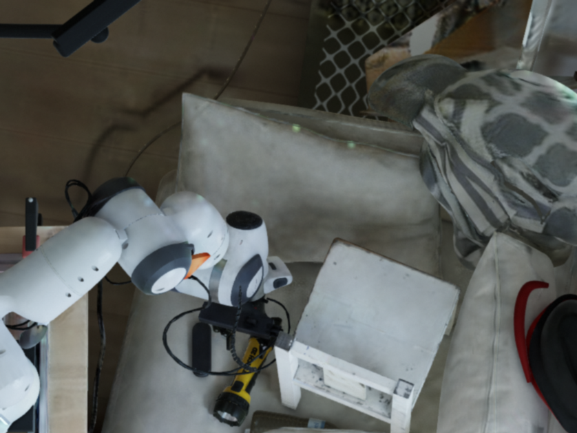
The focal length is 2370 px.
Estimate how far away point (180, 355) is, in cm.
471.4
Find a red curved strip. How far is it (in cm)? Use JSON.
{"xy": [527, 286], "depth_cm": 438.0}
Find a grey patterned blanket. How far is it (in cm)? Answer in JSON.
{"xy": [562, 130], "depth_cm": 447.4}
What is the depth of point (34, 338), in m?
4.19
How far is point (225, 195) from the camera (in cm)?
467.1
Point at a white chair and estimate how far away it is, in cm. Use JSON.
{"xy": [391, 328], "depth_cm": 450.9}
